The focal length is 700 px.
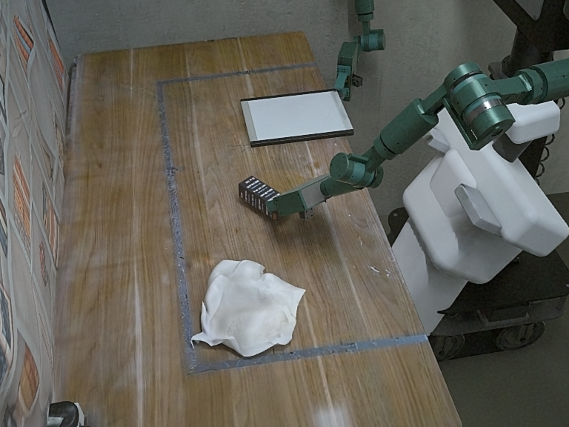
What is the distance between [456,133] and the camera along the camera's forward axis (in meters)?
1.869

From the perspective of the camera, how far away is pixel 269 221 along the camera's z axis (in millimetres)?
1620

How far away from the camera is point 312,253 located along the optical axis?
1541 mm

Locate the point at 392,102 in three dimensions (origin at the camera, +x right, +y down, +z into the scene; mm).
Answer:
(391, -402, 2534)

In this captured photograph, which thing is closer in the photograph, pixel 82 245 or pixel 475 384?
pixel 82 245

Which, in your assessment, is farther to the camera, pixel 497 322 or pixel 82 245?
pixel 497 322

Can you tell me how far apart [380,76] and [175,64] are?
74.2 centimetres

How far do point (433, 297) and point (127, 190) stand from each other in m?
0.905

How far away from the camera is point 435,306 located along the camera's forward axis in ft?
6.610

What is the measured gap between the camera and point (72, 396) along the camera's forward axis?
4.200 ft

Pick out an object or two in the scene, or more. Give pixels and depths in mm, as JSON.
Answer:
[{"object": "black box", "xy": [263, 192], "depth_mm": 1607}, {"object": "white cloth", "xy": [238, 292], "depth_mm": 1456}, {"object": "rectangular panel", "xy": [292, 124], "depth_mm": 1883}]

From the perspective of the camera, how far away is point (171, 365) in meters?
1.329

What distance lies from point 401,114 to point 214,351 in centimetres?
57.3

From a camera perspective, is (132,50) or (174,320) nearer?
(174,320)

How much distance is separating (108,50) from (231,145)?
2.177 feet

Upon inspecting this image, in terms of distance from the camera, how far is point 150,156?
180.6cm

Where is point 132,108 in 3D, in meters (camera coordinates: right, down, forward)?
(-0.431, -0.298, 1.971)

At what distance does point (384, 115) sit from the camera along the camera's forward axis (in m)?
2.565
